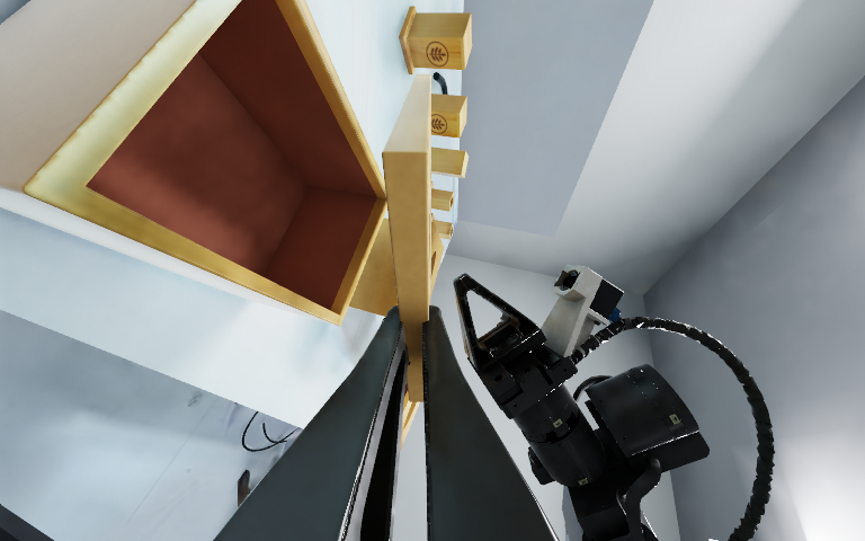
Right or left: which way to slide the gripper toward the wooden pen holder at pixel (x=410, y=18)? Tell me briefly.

Hmm, left.

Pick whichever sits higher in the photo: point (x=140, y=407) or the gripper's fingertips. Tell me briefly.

In the photo, the gripper's fingertips appear higher than point (x=140, y=407).

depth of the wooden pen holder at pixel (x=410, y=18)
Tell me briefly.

Approximately 36.2 cm.

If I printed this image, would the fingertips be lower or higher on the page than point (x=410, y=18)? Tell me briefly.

The fingertips are lower in the image.

